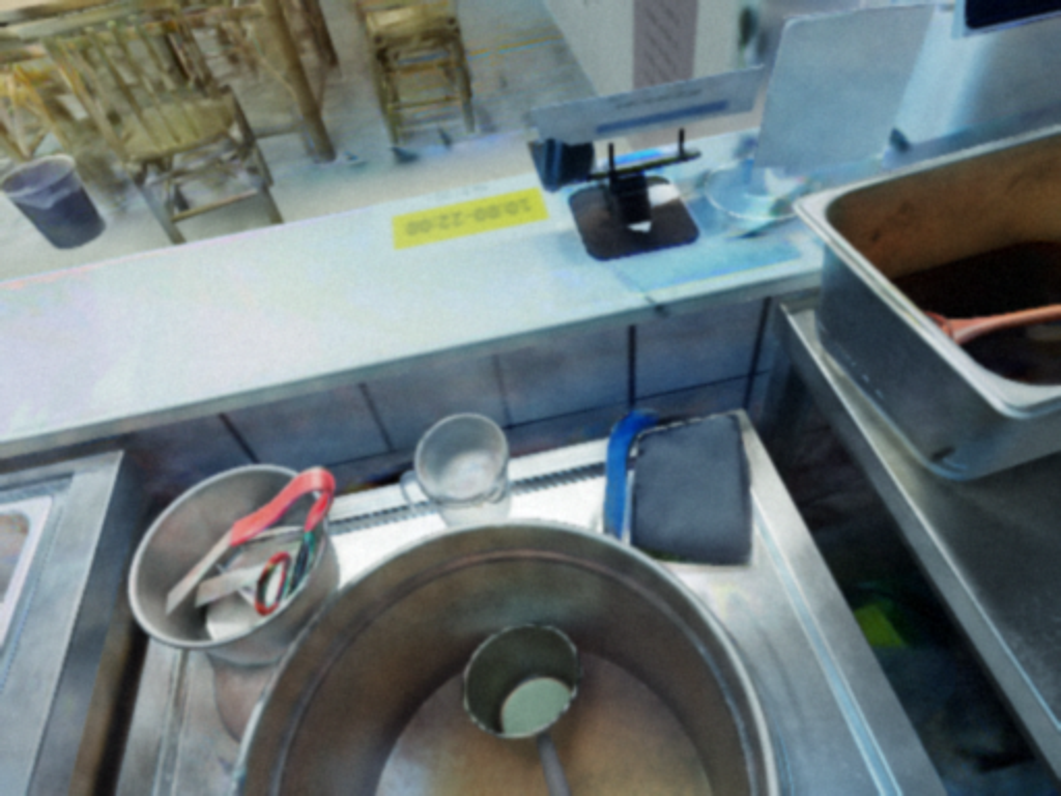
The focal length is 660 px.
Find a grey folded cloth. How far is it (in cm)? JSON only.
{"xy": [682, 496], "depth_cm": 65.5}
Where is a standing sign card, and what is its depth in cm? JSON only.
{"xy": [832, 129], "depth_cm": 68.3}
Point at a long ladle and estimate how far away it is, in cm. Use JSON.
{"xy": [510, 703], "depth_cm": 81.7}
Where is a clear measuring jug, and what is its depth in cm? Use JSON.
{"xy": [446, 459], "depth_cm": 65.0}
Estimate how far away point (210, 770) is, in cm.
56.4
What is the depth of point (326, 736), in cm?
64.5
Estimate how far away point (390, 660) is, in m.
0.72
